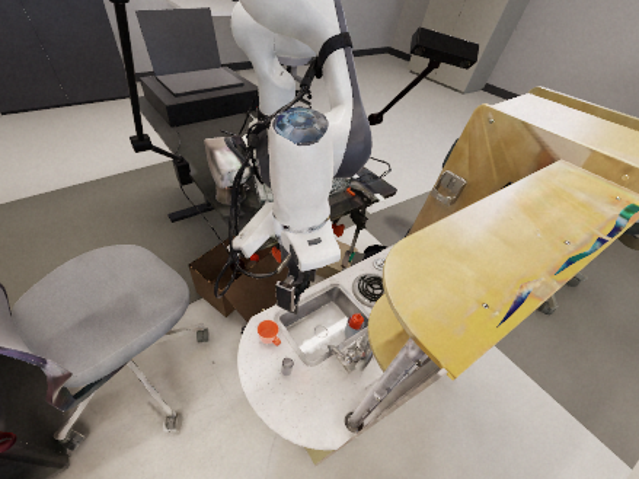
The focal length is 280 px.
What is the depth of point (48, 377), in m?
0.676
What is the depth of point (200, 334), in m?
1.298
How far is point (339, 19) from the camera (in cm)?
38.5
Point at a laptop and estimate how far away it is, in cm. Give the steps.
Position in the image: (169, 45)
Edges: (177, 8), (203, 92)
Apparent span = sqrt((203 - 177)**2 + (92 - 8)**2) = 88 px
True span ~ 38.7 cm
Distance from the camera = focal length * true span / apparent span = 280 * 38.7 / 88 = 123.1 cm
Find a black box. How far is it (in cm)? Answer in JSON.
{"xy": [188, 104], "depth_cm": 117.4}
